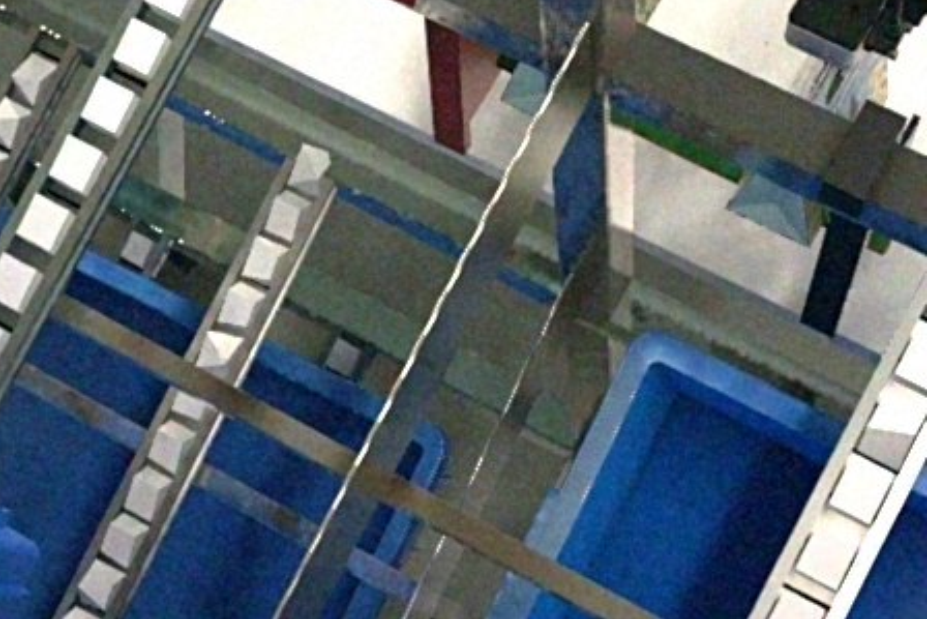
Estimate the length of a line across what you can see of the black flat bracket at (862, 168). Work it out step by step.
Real size ≈ 6.0 cm
Edge pixels: (840, 211), (893, 112)
Size in the image = √((893 - 840)² + (211 - 112)²) = 112 px
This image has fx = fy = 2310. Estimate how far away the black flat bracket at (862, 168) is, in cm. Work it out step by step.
Depth = focal length × real size / size in the image = 2310 × 6.0 / 112 = 123.8 cm
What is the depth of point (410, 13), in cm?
165.5
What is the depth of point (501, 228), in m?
1.214
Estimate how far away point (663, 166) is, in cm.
159.2
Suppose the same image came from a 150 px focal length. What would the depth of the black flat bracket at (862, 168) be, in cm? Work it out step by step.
Depth = focal length × real size / size in the image = 150 × 6.0 / 112 = 8.0 cm
